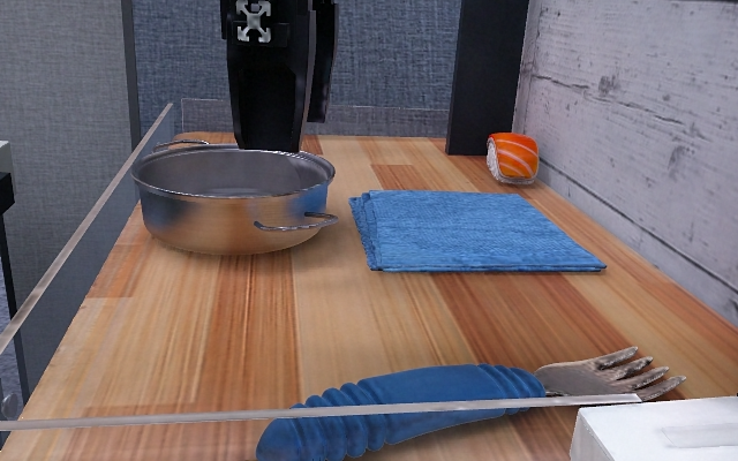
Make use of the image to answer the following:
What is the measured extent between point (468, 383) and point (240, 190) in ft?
0.73

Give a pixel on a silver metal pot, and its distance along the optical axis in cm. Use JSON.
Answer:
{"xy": [228, 206], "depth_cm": 28.1}

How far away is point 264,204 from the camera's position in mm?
285

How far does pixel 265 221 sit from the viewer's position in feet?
0.95

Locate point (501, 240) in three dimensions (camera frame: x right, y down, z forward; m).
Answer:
(0.064, 0.005, 0.316)

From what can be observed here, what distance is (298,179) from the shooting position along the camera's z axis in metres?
0.36

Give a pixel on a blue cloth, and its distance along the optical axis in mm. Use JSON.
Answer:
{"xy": [393, 219], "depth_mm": 336}

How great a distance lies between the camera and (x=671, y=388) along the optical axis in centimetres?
20.6

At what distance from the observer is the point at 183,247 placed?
0.29 meters

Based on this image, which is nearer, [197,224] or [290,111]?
[290,111]

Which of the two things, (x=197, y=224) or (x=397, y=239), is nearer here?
(x=197, y=224)

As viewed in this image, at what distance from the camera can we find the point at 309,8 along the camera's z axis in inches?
7.75

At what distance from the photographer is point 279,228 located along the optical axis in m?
0.27

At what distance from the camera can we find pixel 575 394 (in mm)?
196

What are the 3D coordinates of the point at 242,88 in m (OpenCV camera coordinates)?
(-0.040, -0.045, 0.209)

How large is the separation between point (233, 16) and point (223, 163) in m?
0.18

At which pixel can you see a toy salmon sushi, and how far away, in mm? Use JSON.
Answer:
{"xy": [514, 157], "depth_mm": 426}

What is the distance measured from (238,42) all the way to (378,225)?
0.15 meters

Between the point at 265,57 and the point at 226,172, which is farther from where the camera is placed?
the point at 226,172

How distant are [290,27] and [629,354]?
156mm
